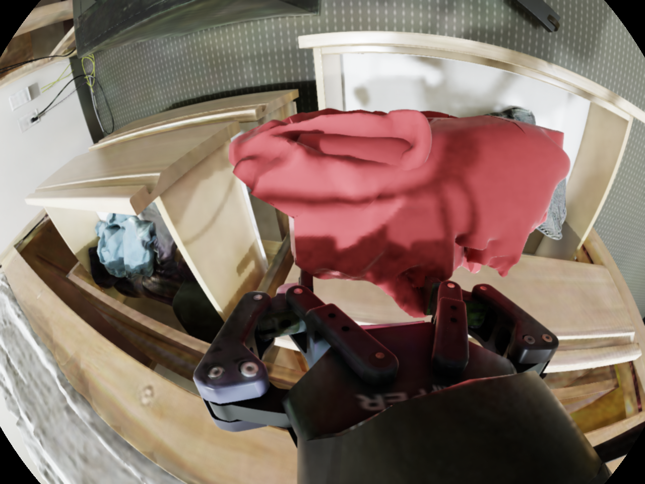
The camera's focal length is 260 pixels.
**Which sits further from the lens, the drawer at x=218, y=199 or point x=360, y=381?**
the drawer at x=218, y=199

**Is point x=587, y=334 at less than 0.49 m from the camera? Yes or no?**
Yes.

**how far away is point x=326, y=273 from the camera in this shot
Report lengths in metres. Round it.**
That's 0.15 m.

